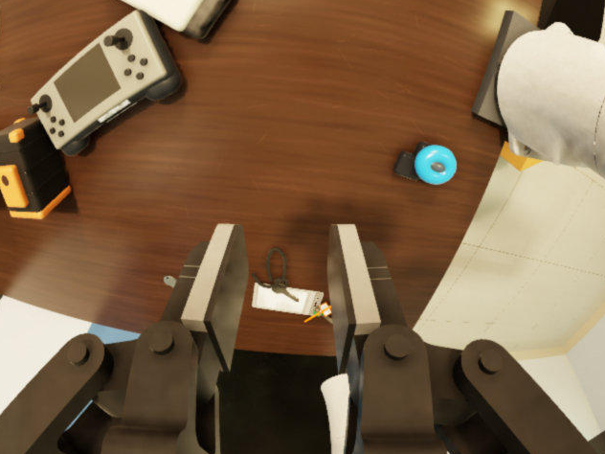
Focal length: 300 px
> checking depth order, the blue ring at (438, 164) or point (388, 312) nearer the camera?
point (388, 312)
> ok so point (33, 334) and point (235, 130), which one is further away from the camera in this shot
point (33, 334)
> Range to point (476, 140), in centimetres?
33.8cm
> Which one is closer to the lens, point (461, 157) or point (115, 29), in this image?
point (115, 29)
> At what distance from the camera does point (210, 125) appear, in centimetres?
33.0cm
